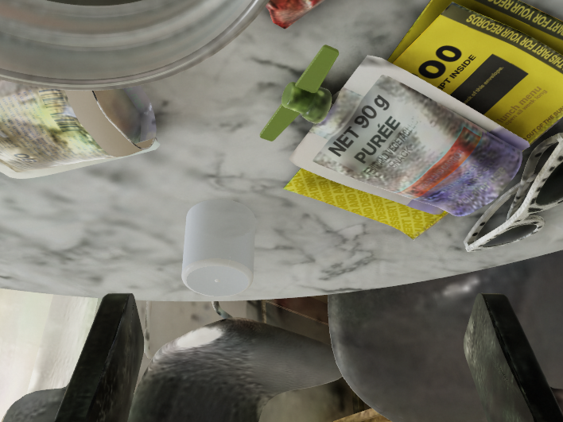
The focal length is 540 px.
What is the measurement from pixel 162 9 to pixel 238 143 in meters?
0.19

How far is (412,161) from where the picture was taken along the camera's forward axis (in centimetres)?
28.7

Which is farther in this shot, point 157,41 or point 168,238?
point 168,238

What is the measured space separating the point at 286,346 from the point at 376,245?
36.59 inches

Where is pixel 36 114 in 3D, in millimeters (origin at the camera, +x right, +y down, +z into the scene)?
(-115, -45, 256)

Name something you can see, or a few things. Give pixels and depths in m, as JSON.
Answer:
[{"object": "sunglasses", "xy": [553, 191], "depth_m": 0.316}, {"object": "food pouch", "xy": [471, 155], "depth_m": 0.284}, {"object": "small white translucent cup", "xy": [207, 246], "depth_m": 0.327}]

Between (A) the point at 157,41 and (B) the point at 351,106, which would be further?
(B) the point at 351,106

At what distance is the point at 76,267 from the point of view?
1.356 ft

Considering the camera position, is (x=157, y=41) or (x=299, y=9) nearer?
(x=157, y=41)

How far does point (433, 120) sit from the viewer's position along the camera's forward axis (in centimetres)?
27.1

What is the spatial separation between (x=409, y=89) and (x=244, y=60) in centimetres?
8.1

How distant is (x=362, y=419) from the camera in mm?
1708

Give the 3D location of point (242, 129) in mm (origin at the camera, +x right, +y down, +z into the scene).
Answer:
(-22, -45, 300)

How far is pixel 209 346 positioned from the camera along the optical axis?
123.1 cm

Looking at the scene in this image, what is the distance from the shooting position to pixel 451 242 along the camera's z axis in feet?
1.30

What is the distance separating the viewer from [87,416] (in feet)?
0.35

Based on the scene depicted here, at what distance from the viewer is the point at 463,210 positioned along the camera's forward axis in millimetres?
319

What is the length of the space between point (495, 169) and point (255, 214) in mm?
153
